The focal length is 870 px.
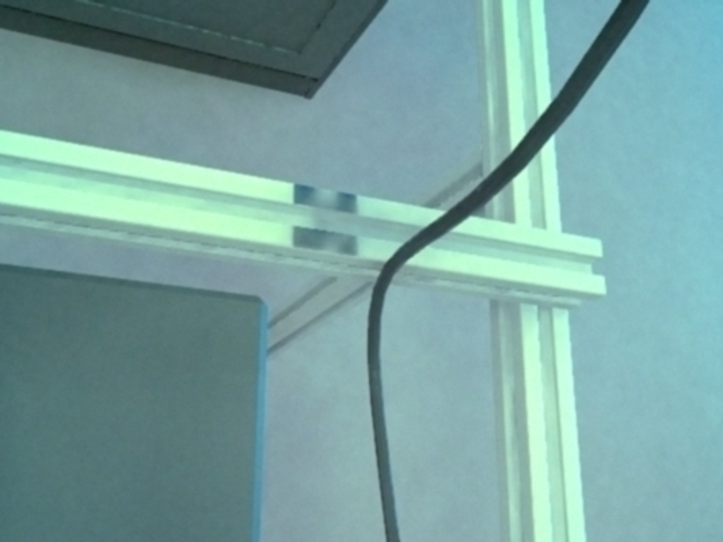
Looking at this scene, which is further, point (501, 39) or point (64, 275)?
point (64, 275)

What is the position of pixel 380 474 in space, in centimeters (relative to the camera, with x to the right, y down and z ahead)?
(0.6, 6.4, 27.3)

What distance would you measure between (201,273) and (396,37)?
0.403 m

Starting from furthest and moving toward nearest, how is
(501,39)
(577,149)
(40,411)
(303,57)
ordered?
(577,149) → (303,57) → (40,411) → (501,39)

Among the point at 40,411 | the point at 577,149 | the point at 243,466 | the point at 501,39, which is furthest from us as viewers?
the point at 577,149

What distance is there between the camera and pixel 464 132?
3.498ft

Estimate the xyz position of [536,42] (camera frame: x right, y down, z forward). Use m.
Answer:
(0.068, -0.088, 0.337)

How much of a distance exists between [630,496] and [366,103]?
0.549 m

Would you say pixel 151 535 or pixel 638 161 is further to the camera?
pixel 638 161

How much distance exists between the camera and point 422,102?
3.453 ft

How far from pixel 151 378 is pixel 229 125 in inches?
23.10

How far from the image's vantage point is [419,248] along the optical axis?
8.97 inches

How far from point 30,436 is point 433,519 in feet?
1.993

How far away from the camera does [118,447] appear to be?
37.1 cm

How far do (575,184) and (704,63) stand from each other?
359 millimetres

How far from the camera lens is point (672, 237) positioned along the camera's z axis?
116.1 centimetres

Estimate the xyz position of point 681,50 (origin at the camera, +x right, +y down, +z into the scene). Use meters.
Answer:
(0.472, -0.325, 1.284)

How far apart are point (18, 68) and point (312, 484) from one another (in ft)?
1.638

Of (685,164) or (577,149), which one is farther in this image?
(685,164)

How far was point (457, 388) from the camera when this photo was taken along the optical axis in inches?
37.60

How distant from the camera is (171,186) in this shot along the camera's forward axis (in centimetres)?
23.7

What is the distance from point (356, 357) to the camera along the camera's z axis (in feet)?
3.001

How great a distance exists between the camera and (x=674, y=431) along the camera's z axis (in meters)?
1.065
